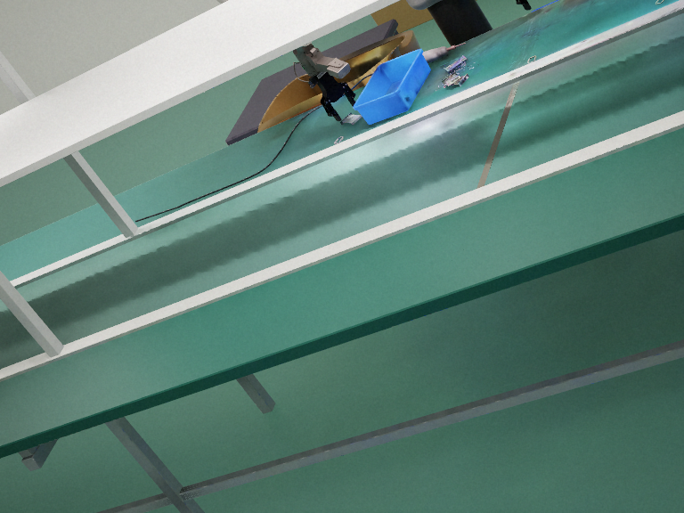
(1) For this image, is the blue plastic bin @ (378, 94) less than 8 meters away from the camera?
[a] Yes
[b] No
Solution: [a]
(2) Who's farther from the camera here, pixel (188, 376) or pixel (77, 171)?
[a] pixel (188, 376)
[b] pixel (77, 171)
Solution: [b]
(3) What distance separates pixel (407, 125) from the camera?
[a] 14.90 meters
[b] 7.76 meters
[c] 28.59 meters
[d] 4.04 meters
Solution: [d]
(4) Could you tell me how far apart pixel (25, 366) and the blue plastic bin @ (378, 94) really are?
[a] 1.24 meters
[b] 0.62 meters
[c] 2.47 meters
Solution: [a]
(5) At what distance from the camera does pixel (634, 130) appear?
[a] 1.71 meters
[b] 3.27 meters
Solution: [b]
(6) Distance of pixel (77, 171) relative to pixel (286, 252)?
[a] 1.72 meters
[b] 0.92 meters
Solution: [b]
(7) Answer this for the image: pixel (286, 252) closer to the camera than pixel (400, 288)?
[a] Yes
[b] No
Solution: [b]
